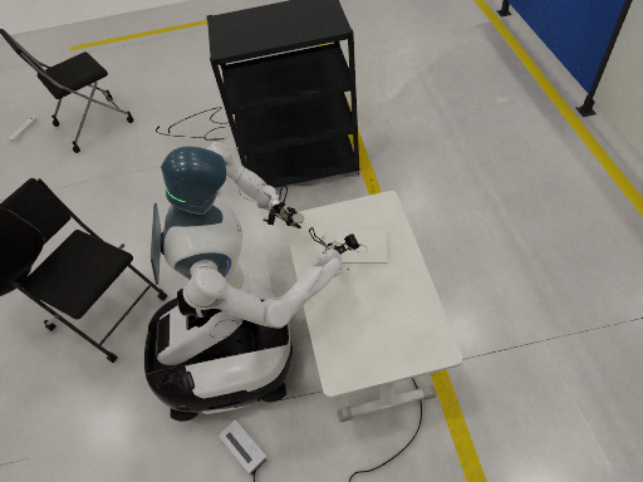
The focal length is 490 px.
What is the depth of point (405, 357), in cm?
198.8
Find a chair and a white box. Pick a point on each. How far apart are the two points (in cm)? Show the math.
Chair: pixel (91, 261), depth ≈ 261.5 cm
White box: pixel (244, 448), depth ≈ 235.9 cm
Difference across the image ≈ 124.9 cm
Depth difference = 261.5 - 235.9 = 25.6 cm
Distance = √(difference across the image² + depth difference²) = √(124.9² + 25.6²) = 127.5 cm
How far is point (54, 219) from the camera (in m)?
2.599
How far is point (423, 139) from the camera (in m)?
3.677
